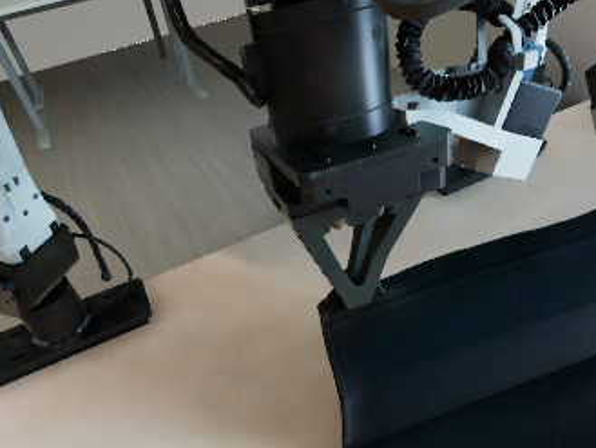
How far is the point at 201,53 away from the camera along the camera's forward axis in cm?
19.2

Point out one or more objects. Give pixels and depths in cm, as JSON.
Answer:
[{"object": "black towel", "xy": [484, 389], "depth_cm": 34.8}]

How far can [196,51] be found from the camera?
7.57 inches

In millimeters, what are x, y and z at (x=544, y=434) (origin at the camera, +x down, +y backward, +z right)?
(171, -337, 197)

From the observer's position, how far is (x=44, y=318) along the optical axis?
0.428 metres

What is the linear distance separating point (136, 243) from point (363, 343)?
69.83 inches

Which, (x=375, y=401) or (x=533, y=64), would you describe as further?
(x=375, y=401)

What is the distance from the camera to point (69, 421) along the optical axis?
1.308 feet

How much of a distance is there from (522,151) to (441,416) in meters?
0.230

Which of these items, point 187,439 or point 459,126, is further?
point 187,439

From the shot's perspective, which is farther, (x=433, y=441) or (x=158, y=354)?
(x=158, y=354)

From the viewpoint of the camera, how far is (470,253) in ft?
0.918

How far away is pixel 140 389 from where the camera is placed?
422 millimetres

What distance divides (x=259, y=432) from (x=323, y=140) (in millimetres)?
297

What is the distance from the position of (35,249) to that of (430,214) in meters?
0.479

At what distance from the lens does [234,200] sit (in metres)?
2.067

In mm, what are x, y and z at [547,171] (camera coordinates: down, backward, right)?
(-70, -654, 359)

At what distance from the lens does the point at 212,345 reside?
0.459 metres
